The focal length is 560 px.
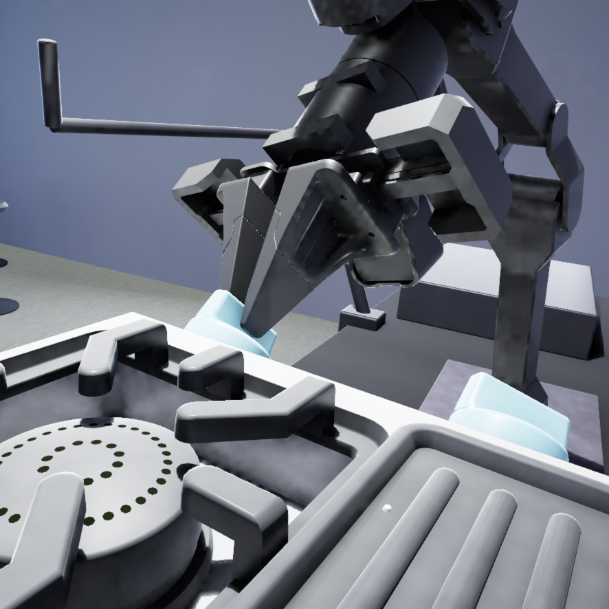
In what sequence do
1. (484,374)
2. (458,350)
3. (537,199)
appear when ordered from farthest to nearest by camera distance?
(458,350) > (537,199) > (484,374)

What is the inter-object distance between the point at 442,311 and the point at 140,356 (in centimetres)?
97.4

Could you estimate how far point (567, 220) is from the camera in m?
0.502

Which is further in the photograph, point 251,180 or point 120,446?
point 251,180

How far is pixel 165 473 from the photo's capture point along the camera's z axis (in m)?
0.145

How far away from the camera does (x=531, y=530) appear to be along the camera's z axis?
0.123 m

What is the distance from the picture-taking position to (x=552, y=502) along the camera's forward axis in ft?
0.435

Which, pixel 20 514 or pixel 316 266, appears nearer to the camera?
pixel 20 514

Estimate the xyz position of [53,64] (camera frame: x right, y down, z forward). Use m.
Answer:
(-0.249, -0.239, 0.562)

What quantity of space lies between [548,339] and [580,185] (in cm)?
60.5

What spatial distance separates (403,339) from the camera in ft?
3.472

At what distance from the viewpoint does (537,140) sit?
475 millimetres

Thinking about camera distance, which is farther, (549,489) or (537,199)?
(537,199)

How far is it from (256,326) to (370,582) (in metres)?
0.148

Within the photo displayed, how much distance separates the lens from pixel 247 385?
0.628 feet

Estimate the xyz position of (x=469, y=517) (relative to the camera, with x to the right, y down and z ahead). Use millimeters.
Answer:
(37, 48, 125)

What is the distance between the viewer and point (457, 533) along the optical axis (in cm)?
12.0

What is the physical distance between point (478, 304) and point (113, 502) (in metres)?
1.028

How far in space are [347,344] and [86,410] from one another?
2.683 feet

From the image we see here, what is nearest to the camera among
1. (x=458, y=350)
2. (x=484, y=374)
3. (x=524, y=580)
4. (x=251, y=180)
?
(x=524, y=580)

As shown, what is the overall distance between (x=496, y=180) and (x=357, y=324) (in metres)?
0.880

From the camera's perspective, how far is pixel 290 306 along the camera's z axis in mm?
248

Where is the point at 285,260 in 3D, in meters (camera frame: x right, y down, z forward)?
(-0.008, -0.019, 0.241)
